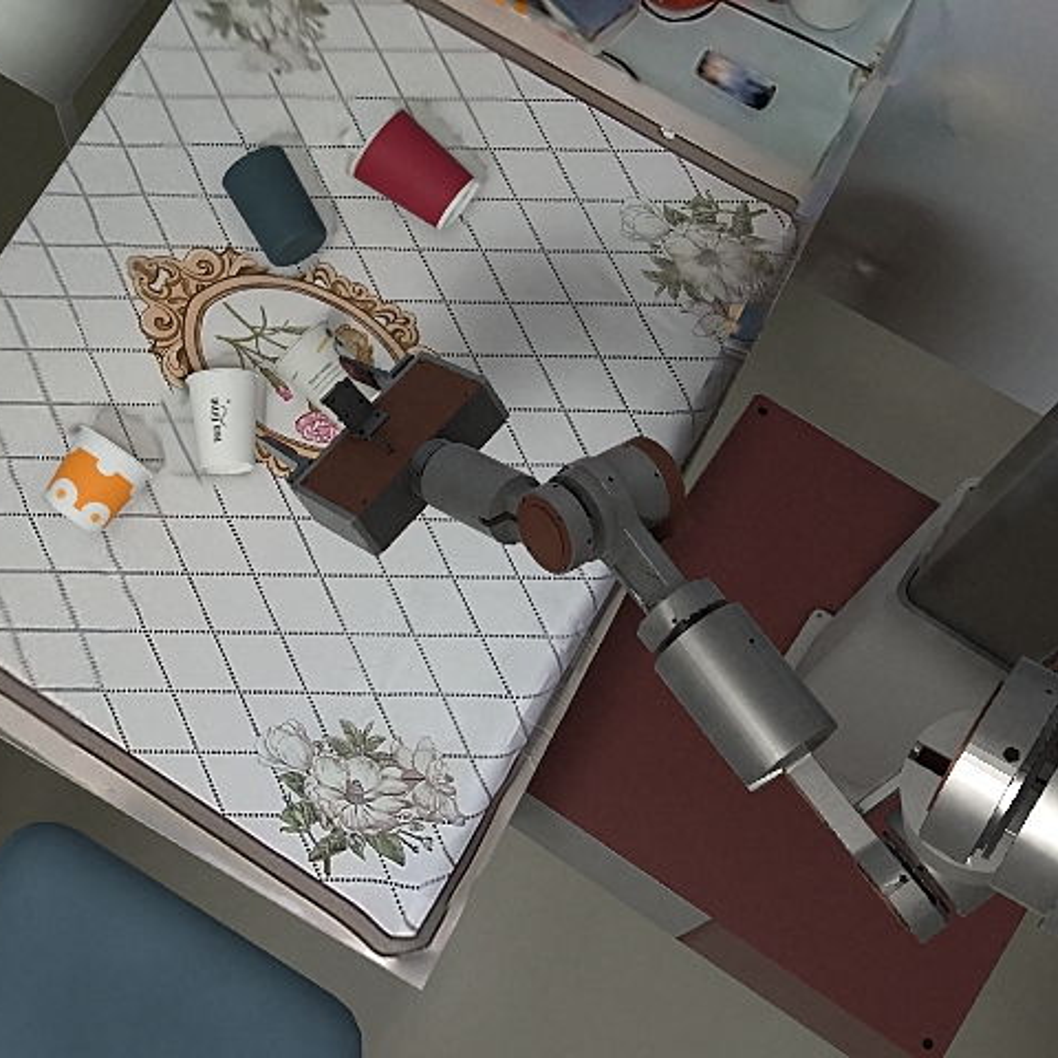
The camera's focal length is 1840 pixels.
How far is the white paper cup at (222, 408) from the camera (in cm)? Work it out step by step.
True span ≈ 10.5 cm
Endpoints: (222, 368), (222, 473)
Span in the image = 473 - 368 = 105 px
Depth = focal length × true span / span in the image = 1840 × 10.5 / 105 = 184.0 cm
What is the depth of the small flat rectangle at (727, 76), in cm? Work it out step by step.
True span ≈ 8.2 cm
Endpoints: (701, 61), (769, 101)
Span in the image = √((769 - 701)² + (101 - 61)²) = 79 px
Depth = focal length × true span / span in the image = 1840 × 8.2 / 79 = 191.0 cm
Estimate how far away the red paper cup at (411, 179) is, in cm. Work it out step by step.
True span ≈ 7.3 cm
Endpoints: (394, 202), (439, 143)
Span in the image = √((439 - 394)² + (202 - 143)²) = 74 px
Depth = focal length × true span / span in the image = 1840 × 7.3 / 74 = 181.5 cm
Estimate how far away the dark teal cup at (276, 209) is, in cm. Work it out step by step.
True span ≈ 11.8 cm
Endpoints: (245, 154), (304, 259)
Span in the image = √((304 - 245)² + (259 - 154)²) = 120 px
Depth = focal length × true span / span in the image = 1840 × 11.8 / 120 = 180.9 cm
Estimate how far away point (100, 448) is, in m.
1.710
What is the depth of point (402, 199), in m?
1.827
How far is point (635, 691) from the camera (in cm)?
214.4
